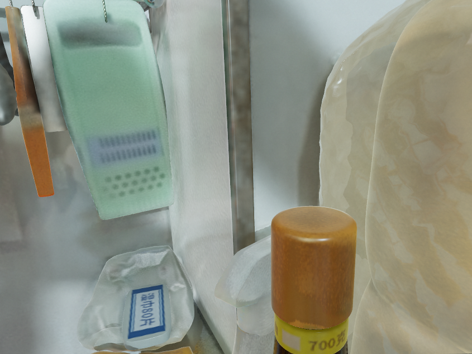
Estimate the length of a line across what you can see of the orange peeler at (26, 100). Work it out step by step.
Physical size ≈ 20.0 cm
Opposite edges: (8, 6), (46, 196)
Apparent size = sqrt((46 - 8)^2 + (196 - 6)^2) = 194 px
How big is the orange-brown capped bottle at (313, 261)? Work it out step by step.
Physical size ≈ 4.6 cm
Opposite edges: (313, 206), (313, 329)
Apparent size = 329 - 206 = 123 px
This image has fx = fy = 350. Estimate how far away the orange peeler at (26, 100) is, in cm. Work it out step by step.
Distance = focal length * physical size / apparent size = 350 * 20.0 / 194 = 36.1 cm
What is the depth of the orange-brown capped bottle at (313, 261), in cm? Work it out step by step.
Distance = focal length * physical size / apparent size = 350 * 4.6 / 123 = 13.1 cm
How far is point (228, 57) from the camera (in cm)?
28.5
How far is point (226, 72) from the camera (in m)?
0.293
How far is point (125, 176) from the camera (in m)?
0.449
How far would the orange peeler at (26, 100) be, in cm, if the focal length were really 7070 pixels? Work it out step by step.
Distance = focal length * physical size / apparent size = 7070 * 20.0 / 194 = 728.9 cm
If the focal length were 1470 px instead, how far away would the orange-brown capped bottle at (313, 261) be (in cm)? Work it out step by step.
Distance = focal length * physical size / apparent size = 1470 * 4.6 / 123 = 55.0 cm
